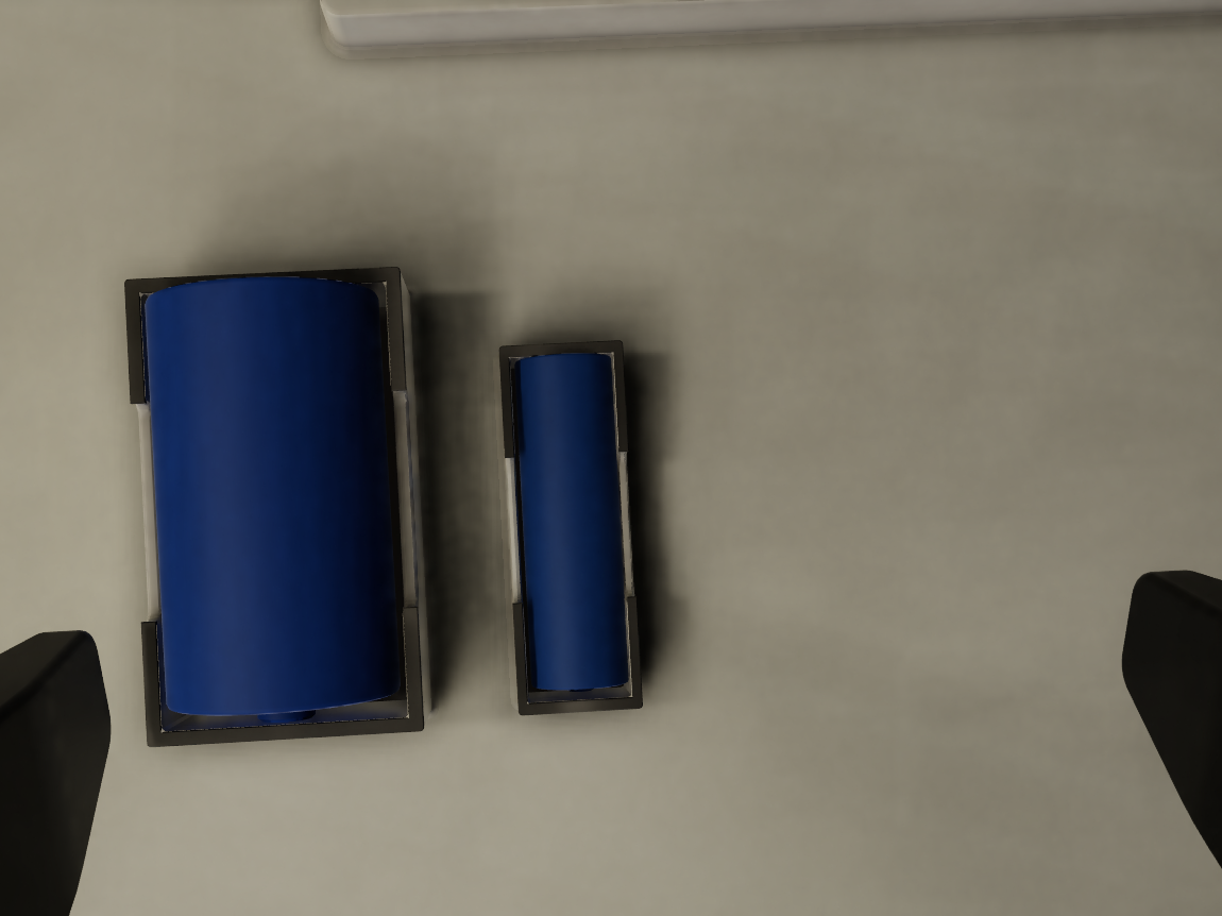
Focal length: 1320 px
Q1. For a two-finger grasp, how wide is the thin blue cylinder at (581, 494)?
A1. 1.5 centimeters.

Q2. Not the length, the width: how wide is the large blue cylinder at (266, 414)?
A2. 3.2 centimeters.

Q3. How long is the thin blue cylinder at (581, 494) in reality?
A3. 4.9 centimeters.

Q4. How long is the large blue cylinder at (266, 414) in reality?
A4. 5.9 centimeters.

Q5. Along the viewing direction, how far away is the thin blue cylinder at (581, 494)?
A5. 19.2 centimeters.

